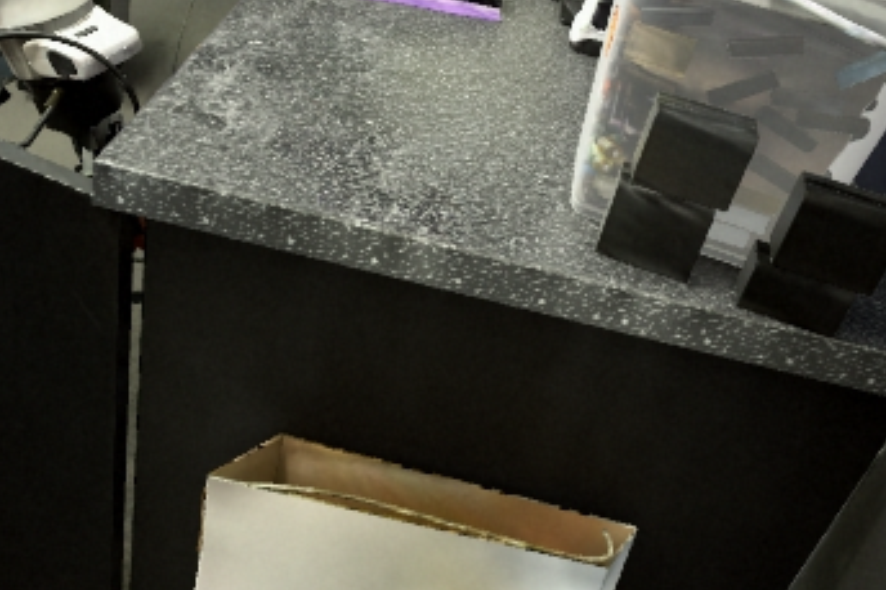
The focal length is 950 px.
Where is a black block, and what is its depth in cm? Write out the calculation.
Location: (828, 217)
Opposite edges: (824, 280), (854, 185)
Size in pixels = sqrt((854 - 824)^2 + (280 - 185)^2) = 100 px
Actual size ≈ 6.7 cm
Depth = focal length * actual size / size in pixels = 950 * 6.7 / 100 = 63.6 cm
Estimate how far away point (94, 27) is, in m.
0.808
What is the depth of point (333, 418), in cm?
77.6
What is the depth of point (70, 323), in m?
0.752
